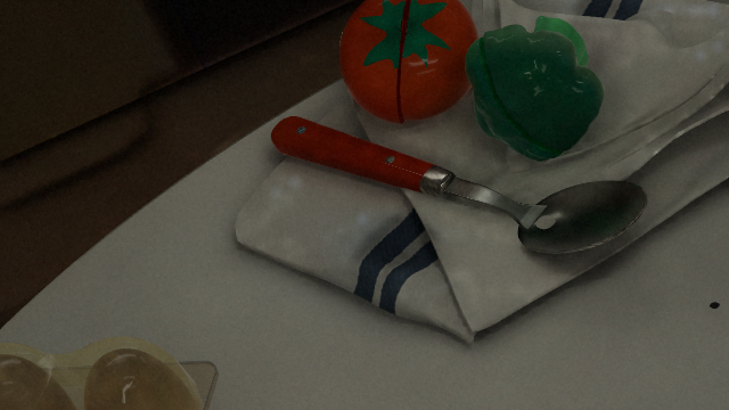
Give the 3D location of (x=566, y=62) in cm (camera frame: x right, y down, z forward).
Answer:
(7.8, -5.5, 92.7)

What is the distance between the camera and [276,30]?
140.3cm

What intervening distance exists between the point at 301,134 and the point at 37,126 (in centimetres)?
42.8

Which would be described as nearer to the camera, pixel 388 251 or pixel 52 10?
pixel 388 251

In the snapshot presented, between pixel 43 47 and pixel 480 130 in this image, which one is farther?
pixel 43 47

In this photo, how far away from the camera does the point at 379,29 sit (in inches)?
38.77

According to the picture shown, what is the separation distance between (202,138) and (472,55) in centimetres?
45.2

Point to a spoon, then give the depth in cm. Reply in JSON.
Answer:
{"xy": [619, 201], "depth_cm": 91.7}

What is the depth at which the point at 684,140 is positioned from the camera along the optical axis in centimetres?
94.3

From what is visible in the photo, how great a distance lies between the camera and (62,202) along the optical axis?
1372mm

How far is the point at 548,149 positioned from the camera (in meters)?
0.943

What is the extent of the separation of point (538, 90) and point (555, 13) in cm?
10.2

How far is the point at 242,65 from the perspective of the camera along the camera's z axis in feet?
4.630

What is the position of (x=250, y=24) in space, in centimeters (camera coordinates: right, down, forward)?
(-6.7, -10.5, 139.6)

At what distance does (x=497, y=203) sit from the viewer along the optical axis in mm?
946

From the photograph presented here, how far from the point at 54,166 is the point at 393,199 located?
0.467 meters

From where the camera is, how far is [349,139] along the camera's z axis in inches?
39.15
